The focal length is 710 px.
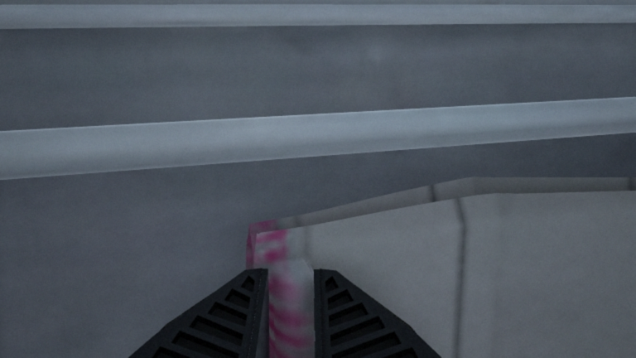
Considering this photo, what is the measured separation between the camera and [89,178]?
17.6cm

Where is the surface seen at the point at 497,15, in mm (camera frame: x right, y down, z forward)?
(36, -33, 142)

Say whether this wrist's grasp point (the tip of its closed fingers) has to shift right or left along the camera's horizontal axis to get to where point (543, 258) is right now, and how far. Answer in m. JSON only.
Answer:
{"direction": "right", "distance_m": 0.056}

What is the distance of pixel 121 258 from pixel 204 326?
7.1cm

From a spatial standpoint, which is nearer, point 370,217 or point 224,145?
point 224,145

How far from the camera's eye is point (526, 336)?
16.5 centimetres

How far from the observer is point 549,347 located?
0.167 m

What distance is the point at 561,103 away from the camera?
10.2 cm

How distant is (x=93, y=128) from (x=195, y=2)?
2.91 inches

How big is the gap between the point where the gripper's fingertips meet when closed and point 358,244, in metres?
0.022

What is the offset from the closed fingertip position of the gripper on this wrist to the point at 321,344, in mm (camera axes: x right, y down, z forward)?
(6, -3, -24)

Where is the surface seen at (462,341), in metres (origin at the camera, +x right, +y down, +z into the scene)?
(0.033, 0.037, 0.161)

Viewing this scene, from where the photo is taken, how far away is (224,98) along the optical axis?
182mm

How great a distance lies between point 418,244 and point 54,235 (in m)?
0.091

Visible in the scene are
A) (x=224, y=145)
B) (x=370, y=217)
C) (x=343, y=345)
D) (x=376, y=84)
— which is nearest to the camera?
(x=224, y=145)

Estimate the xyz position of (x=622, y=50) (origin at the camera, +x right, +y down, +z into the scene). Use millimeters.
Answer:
(95, -40, 220)

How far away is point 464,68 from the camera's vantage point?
0.666 feet

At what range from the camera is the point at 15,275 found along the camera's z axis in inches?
6.92

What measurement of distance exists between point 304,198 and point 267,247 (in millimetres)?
62

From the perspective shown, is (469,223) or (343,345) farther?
(469,223)

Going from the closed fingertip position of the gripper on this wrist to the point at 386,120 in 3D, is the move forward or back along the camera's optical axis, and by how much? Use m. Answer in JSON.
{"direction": "back", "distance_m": 0.047}

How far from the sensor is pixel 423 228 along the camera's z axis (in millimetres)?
149

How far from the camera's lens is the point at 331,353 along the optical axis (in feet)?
0.367

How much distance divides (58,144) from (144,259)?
0.367 ft

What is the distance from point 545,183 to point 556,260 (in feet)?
0.062

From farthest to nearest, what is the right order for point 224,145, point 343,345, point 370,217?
1. point 370,217
2. point 343,345
3. point 224,145

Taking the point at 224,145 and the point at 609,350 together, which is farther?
the point at 609,350
